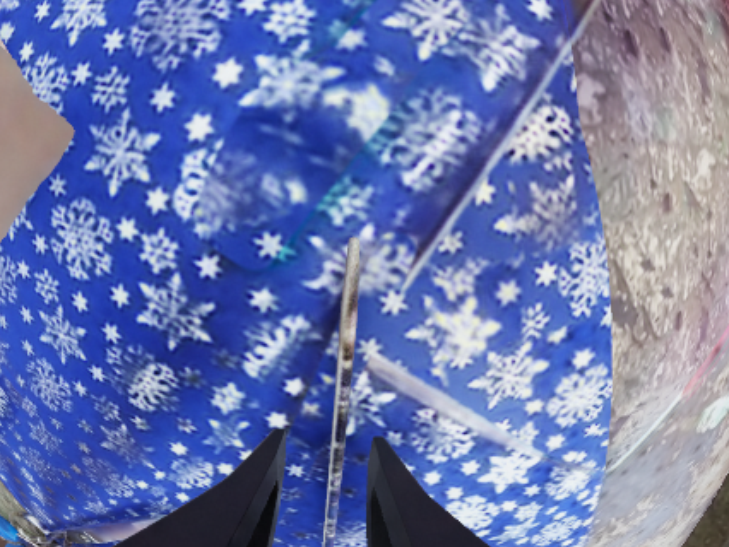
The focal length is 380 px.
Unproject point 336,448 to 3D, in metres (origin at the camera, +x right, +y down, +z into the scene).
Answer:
(-0.008, 0.056, 0.112)

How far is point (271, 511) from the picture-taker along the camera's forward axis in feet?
0.269

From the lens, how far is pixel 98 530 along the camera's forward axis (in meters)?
0.134

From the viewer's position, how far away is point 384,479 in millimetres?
76

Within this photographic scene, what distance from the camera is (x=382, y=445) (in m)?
0.093

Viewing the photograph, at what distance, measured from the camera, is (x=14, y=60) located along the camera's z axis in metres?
0.068

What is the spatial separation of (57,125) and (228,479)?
0.105 metres

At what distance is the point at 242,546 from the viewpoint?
0.052 metres

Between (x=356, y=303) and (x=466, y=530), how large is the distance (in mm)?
60

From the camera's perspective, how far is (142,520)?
0.419ft

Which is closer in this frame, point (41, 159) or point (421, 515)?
point (421, 515)

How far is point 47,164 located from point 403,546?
0.131 meters

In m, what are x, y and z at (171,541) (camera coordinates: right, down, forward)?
(-0.028, 0.040, 0.041)

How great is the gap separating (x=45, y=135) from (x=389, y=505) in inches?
5.25

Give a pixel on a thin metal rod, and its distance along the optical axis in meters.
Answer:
[353, 269], 0.094 meters

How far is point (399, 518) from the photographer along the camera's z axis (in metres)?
0.059

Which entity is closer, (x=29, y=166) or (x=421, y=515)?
(x=421, y=515)
